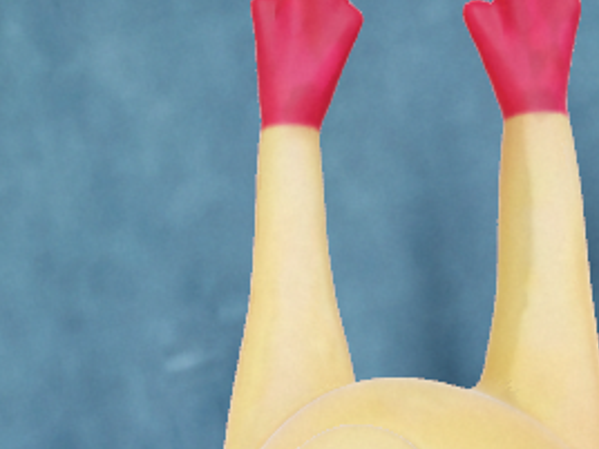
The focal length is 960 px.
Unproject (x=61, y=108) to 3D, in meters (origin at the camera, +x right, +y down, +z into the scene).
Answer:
(-0.071, -0.035, 0.308)

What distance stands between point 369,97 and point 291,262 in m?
0.131

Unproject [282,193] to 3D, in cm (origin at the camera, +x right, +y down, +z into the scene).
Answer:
(-0.3, -0.6, 17.8)

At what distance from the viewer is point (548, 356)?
16.1 cm

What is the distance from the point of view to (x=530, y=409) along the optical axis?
0.515 ft

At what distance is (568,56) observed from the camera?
6.75 inches

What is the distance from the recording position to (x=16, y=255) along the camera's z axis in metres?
0.308

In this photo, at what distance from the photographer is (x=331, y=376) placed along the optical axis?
0.171m

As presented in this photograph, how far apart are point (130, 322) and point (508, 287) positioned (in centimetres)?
16.1

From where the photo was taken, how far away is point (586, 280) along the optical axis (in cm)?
16.9

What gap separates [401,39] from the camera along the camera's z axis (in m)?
0.296

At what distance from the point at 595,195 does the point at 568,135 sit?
0.403 feet

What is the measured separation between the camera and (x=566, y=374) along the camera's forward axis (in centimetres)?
16.0

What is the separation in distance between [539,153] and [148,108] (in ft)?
0.536

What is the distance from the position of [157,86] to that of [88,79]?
0.021m

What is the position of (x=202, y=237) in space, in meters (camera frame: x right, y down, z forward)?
(-0.029, 0.004, 0.301)

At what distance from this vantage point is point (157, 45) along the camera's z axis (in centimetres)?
30.5
